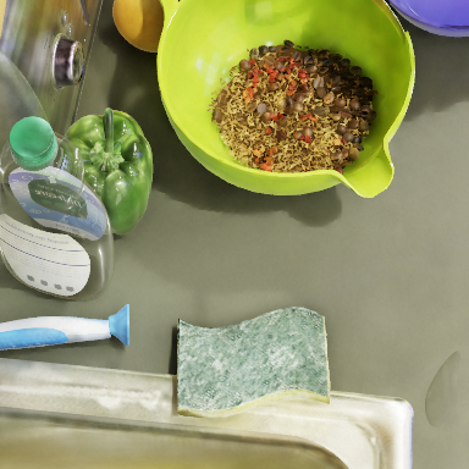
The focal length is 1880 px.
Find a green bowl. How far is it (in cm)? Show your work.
Location: (185, 51)
Opposite edges: (161, 98), (410, 98)
Apparent span = 410 − 161 = 249 px
Real span ≈ 18.4 cm
Depth = focal length × real span / apparent span = 1880 × 18.4 / 249 = 138.9 cm
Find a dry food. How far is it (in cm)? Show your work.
Location: (315, 115)
Opposite edges: (212, 102), (376, 117)
Apparent span = √((376 − 212)² + (117 − 102)²) = 165 px
Real span ≈ 12.6 cm
Depth = focal length × real span / apparent span = 1880 × 12.6 / 165 = 143.6 cm
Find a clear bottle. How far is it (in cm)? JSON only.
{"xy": [76, 242], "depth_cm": 128.3}
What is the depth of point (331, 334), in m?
1.378
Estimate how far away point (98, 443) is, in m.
1.382
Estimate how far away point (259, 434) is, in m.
1.345
